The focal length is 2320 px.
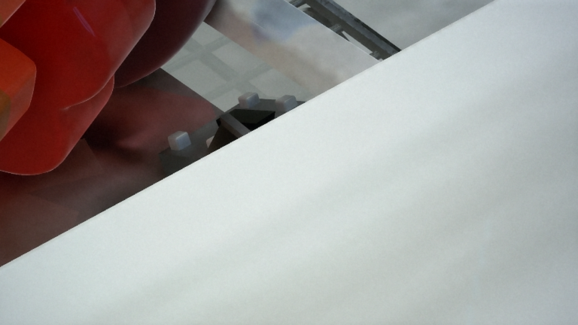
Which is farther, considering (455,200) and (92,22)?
(92,22)

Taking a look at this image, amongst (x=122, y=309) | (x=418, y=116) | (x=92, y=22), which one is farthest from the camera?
(x=92, y=22)

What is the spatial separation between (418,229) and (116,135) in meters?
0.34

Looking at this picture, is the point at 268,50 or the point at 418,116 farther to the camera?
the point at 268,50

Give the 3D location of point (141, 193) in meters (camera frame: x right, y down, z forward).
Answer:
(-0.018, 0.004, 0.289)

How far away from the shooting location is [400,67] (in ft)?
1.01

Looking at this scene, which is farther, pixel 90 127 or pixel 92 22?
pixel 90 127

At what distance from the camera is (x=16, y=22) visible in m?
0.56

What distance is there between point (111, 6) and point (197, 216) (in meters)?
0.28

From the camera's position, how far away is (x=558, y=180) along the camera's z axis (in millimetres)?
293

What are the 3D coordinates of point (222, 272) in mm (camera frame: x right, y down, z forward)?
(-8, 13, 279)

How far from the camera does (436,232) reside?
0.28 meters

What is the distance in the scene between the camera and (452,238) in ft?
0.93

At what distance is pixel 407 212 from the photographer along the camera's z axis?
0.29m

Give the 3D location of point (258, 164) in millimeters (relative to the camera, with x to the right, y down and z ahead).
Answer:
(-4, 0, 294)

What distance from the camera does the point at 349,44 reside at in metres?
0.60

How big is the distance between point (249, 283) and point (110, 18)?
0.28 meters

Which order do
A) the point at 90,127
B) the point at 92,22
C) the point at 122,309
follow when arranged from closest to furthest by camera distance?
the point at 122,309 < the point at 92,22 < the point at 90,127

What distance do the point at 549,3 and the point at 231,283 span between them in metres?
0.07

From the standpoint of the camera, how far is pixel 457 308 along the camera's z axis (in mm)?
276

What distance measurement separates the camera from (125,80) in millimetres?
632
